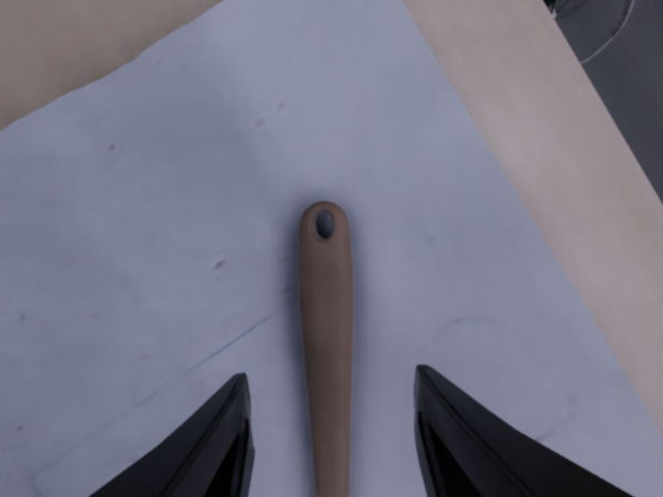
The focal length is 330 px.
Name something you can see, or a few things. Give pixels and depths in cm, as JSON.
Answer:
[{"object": "ladle", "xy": [320, 334], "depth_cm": 13.4}]

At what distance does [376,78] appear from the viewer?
0.150 metres

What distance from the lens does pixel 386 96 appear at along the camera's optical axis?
0.150 metres

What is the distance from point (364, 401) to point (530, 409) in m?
0.080

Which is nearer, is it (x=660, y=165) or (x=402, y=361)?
(x=402, y=361)

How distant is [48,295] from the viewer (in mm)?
143

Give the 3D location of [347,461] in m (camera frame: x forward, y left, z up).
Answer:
(0.140, -0.007, -0.092)

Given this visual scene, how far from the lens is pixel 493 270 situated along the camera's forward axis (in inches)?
6.11

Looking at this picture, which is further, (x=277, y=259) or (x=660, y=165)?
(x=660, y=165)

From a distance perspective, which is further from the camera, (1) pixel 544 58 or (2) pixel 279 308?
(1) pixel 544 58

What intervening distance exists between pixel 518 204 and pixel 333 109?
0.097 meters

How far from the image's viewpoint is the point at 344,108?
0.149 meters

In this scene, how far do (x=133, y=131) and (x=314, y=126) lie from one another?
3.17 inches

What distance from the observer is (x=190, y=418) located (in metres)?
0.069

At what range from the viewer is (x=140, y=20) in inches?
6.37

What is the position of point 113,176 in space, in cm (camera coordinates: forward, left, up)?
(14.4, 9.8, 3.2)

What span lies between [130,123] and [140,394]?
4.81 inches

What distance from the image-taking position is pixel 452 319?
155 millimetres
